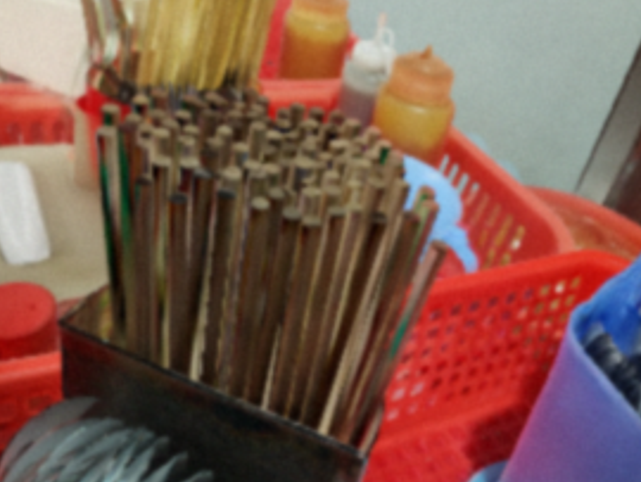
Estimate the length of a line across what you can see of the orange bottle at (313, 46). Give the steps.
True size ≈ 6.8 cm
Opposite edges: (280, 42), (346, 50)
Size in the image = √((346 - 280)² + (50 - 42)²) = 66 px
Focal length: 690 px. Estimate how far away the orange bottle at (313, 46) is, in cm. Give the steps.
Distance = focal length · true size / size in the image = 690 · 6.8 / 66 = 71.1 cm
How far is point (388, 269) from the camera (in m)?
0.213
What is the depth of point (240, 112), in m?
0.228
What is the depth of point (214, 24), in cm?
48.9
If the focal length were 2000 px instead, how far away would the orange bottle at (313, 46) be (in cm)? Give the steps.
Distance = focal length · true size / size in the image = 2000 · 6.8 / 66 = 206.1 cm
